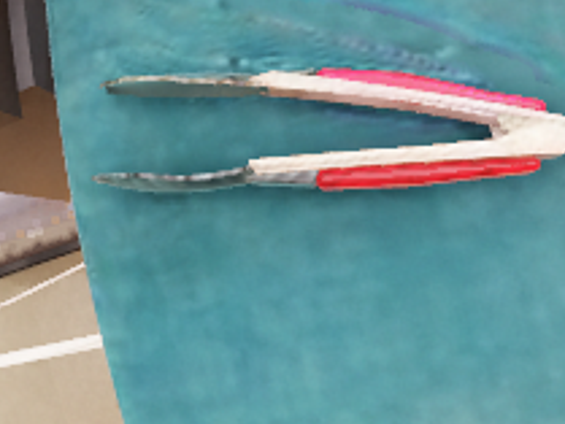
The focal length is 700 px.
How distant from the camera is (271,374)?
31.8cm

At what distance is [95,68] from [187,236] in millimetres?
98

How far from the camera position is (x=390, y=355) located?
0.31 metres

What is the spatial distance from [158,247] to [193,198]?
0.03 meters

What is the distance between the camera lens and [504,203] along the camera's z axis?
0.30m

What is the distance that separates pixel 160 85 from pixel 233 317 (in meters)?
0.11

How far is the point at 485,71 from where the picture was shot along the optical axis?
1.017 ft

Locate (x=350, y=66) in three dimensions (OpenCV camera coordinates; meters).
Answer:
(0.030, -0.068, 0.320)

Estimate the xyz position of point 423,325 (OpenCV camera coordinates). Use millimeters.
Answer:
(63, 51, 308)

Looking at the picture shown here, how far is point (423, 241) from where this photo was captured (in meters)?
0.31

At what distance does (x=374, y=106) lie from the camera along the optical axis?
12.49 inches

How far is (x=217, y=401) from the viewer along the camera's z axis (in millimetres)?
322

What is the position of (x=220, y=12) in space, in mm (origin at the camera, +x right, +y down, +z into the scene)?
(-32, -97, 333)

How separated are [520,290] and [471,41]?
11.7 cm

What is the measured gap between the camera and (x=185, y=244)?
328 millimetres

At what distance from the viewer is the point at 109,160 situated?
1.107 feet
